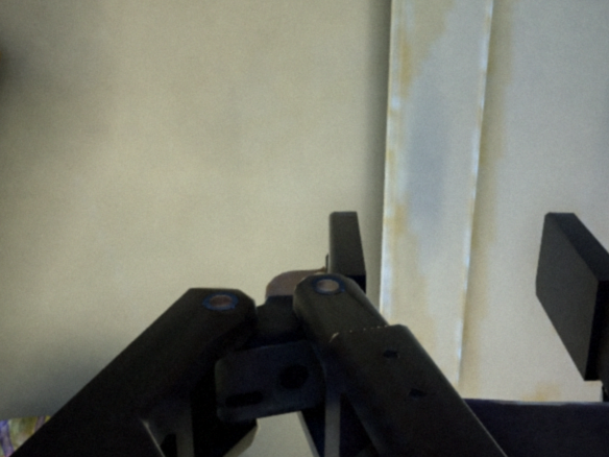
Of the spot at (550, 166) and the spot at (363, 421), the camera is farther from the spot at (550, 166).
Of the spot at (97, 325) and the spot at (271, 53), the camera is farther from the spot at (97, 325).
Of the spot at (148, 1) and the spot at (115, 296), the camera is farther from the spot at (115, 296).
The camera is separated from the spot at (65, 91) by 8.3 inches.
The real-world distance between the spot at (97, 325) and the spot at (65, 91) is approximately 3.1 inches.
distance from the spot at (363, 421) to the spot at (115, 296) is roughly 6.3 inches
